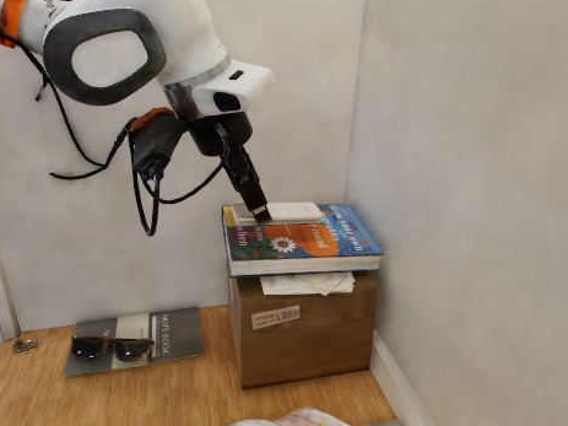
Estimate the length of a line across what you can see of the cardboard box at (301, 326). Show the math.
True size ~ 22.2 cm
Edge pixels: (232, 326), (374, 326)
Size in pixels = 374 - 232 = 142 px
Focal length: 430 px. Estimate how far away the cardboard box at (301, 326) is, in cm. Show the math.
Depth = focal length * true size / size in pixels = 430 * 22.2 / 142 = 67.2 cm
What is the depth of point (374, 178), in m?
0.699
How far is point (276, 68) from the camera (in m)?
0.698
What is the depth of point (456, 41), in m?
0.476
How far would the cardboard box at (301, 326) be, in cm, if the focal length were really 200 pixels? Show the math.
Depth = focal length * true size / size in pixels = 200 * 22.2 / 142 = 31.3 cm
